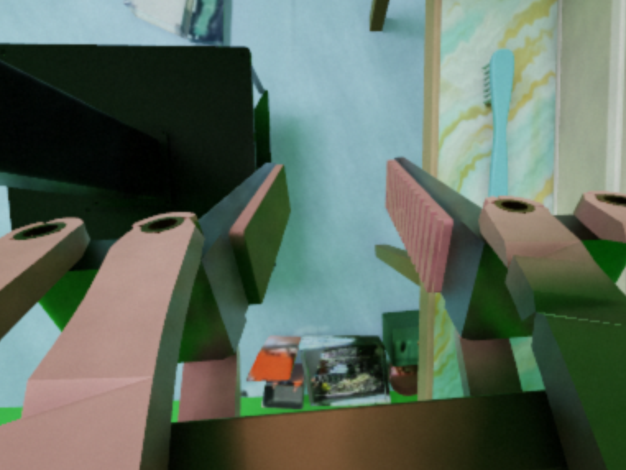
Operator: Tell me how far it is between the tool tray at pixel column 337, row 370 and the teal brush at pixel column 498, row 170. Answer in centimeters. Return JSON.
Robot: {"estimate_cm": 88.4}
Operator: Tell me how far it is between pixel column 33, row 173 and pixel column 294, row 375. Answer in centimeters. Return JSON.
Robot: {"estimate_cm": 82.9}
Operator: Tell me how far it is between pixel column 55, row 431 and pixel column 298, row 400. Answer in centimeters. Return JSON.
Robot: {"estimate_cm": 101.8}
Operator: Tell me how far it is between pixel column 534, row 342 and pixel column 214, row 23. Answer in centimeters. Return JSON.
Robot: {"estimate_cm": 123.8}
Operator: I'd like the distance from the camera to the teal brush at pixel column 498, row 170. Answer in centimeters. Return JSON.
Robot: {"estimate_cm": 17.7}
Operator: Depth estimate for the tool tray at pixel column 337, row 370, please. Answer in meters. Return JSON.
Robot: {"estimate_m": 0.898}
